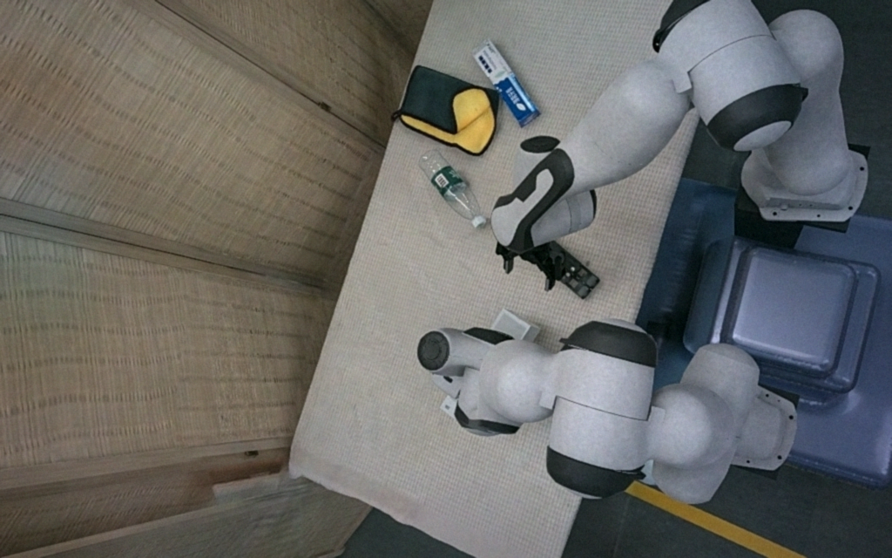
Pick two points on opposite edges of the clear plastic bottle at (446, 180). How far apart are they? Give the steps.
True size ≈ 20.6 cm
Endpoints: (424, 154), (477, 217)
Size in the image = √((477 − 424)² + (217 − 154)²) = 82 px
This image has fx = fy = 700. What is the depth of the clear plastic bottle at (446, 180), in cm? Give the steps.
Distance from the camera = focal length × true size / size in the image = 700 × 20.6 / 82 = 175.9 cm
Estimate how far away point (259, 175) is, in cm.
173.0
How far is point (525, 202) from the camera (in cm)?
107.5
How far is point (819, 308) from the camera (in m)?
1.348
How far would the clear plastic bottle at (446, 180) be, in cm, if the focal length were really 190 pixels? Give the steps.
Distance from the camera = focal length × true size / size in the image = 190 × 20.6 / 82 = 47.7 cm
